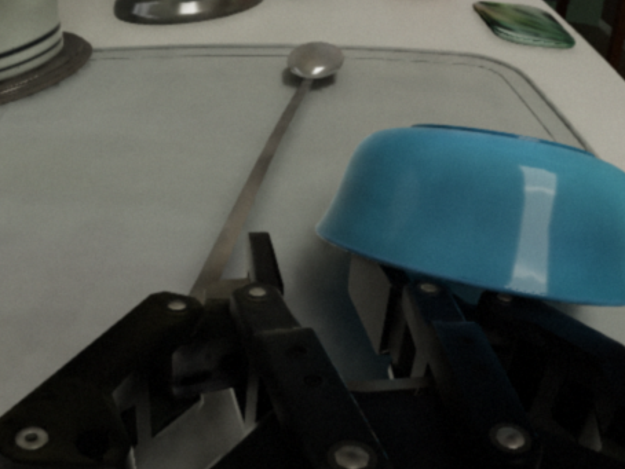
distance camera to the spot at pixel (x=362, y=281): 16.1 centimetres
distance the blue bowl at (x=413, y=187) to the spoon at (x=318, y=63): 21.5 centimetres
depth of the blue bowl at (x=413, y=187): 14.2 centimetres
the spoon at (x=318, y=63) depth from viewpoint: 33.4 centimetres
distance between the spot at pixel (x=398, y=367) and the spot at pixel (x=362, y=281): 3.3 centimetres
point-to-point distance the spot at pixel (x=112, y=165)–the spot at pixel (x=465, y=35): 32.9 centimetres
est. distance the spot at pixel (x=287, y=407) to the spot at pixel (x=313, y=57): 29.2 centimetres
